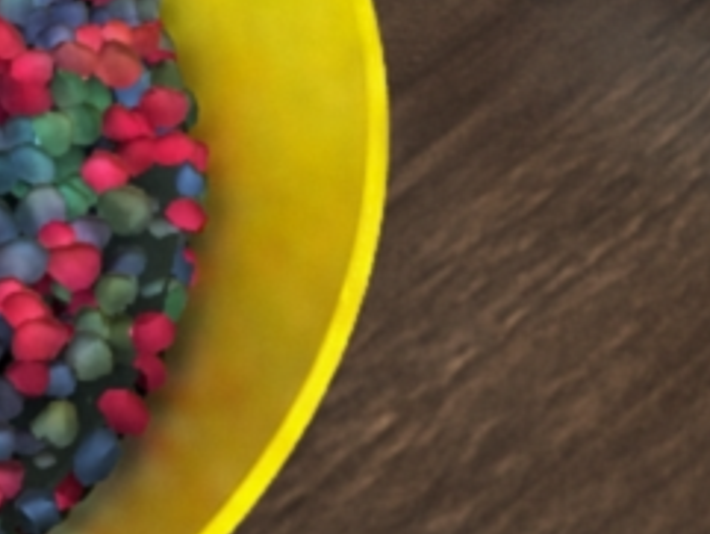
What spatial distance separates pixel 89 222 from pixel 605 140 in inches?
4.92

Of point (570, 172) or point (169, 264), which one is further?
point (570, 172)

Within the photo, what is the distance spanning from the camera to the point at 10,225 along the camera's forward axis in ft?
0.643

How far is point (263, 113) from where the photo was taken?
20.6 cm

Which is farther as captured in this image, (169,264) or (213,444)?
(169,264)

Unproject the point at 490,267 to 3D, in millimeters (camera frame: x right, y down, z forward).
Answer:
(23, 0, 275)

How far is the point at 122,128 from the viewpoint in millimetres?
208

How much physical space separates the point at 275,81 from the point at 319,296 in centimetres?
3.8

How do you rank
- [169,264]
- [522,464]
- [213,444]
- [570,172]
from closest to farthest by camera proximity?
[213,444], [169,264], [522,464], [570,172]

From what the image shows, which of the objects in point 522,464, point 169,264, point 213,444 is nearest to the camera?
point 213,444

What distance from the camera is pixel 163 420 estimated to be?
19.0cm

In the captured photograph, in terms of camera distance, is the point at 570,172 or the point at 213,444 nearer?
the point at 213,444

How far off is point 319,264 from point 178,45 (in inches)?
2.07

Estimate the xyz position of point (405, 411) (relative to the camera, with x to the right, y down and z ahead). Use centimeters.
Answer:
(0.8, 2.3, 25.7)

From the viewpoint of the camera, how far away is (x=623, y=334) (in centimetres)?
27.6

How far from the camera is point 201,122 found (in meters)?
0.216

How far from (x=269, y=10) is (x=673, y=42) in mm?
128

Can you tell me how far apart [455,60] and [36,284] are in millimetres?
120

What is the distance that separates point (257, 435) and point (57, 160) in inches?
2.27

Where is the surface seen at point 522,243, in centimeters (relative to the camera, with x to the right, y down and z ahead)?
(2.9, -0.4, 27.9)

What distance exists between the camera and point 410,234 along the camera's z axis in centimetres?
27.3

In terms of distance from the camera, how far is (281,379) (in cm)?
17.4

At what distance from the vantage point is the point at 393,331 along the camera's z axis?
0.263 m
